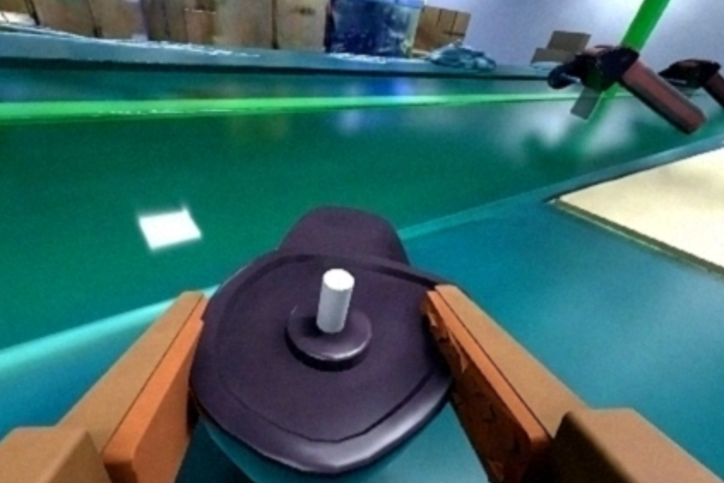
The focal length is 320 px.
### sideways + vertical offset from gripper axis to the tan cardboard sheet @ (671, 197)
Right: 28.3 cm; down: 1.4 cm.

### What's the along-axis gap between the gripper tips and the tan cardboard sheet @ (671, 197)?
19.3 cm.

